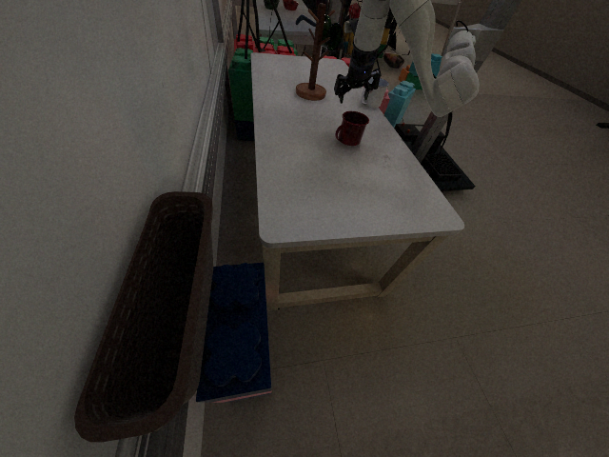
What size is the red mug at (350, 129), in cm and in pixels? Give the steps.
Actual size ≈ 12.8 cm
Opposite edges: (345, 144), (358, 112)
Apparent size = √((358 − 345)² + (144 − 112)²) = 35 px
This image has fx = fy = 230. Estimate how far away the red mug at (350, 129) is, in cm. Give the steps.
Distance from the camera = focal length × actual size ÷ apparent size = 230 × 12.8 ÷ 35 = 84.1 cm
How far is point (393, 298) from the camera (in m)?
1.075
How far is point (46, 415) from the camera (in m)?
0.227
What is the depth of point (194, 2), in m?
0.956
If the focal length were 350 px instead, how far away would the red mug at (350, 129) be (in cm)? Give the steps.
Distance from the camera = focal length × actual size ÷ apparent size = 350 × 12.8 ÷ 35 = 128.0 cm
